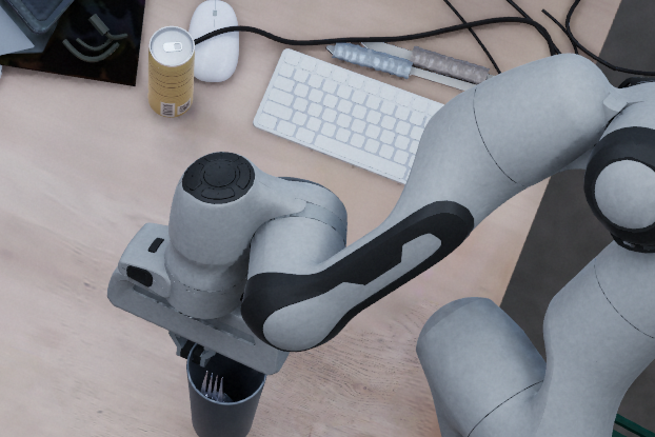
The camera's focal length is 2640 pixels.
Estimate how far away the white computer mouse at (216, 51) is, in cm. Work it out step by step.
Physical size ~ 5.6 cm
Opposite edges: (216, 35), (216, 81)
Apparent size = 81 - 35 = 46 px
Depth = focal length * physical size / apparent size = 2640 * 5.6 / 46 = 321.4 cm
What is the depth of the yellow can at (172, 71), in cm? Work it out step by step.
Physical size ~ 5.3 cm
Opposite edges: (148, 71), (193, 72)
Apparent size = sqrt((193 - 148)**2 + (72 - 71)**2) = 45 px
Depth = focal length * physical size / apparent size = 2640 * 5.3 / 45 = 310.9 cm
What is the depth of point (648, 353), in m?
2.52
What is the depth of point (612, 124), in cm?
244.9
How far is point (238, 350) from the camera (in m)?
2.75
